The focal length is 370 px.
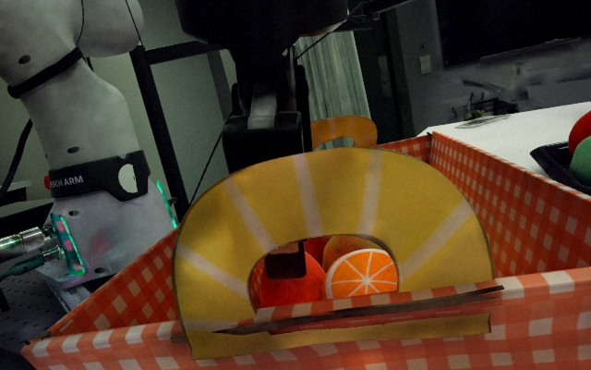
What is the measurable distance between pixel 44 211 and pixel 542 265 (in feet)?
3.652

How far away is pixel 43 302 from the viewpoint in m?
0.497

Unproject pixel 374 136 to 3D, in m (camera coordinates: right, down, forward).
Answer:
(0.071, -0.043, 0.330)

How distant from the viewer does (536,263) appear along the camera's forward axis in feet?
0.473

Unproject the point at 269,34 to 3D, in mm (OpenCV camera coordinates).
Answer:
(-10, -55, 135)

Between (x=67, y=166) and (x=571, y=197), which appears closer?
(x=571, y=197)

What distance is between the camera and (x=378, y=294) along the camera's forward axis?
0.299 feet

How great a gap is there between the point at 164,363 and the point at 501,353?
0.292ft

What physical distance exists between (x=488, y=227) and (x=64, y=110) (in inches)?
17.83

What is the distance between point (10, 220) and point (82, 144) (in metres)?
0.649

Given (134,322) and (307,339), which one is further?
(134,322)

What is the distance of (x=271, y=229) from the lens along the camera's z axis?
0.098 metres

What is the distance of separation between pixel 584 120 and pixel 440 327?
45.5cm

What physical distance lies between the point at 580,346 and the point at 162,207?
1.701 feet

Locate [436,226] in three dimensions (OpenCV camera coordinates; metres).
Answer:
(0.034, 0.010, 0.089)

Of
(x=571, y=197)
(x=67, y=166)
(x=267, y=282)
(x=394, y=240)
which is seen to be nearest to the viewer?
(x=394, y=240)

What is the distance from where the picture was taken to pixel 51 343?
0.106 meters

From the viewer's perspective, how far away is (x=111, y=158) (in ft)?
1.485

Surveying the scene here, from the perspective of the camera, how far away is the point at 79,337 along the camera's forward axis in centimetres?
10.5

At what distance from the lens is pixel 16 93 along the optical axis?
42.4 centimetres

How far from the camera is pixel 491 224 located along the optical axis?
0.190 m

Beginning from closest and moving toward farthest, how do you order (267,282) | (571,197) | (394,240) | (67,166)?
1. (394,240)
2. (571,197)
3. (267,282)
4. (67,166)

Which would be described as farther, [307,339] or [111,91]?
[111,91]
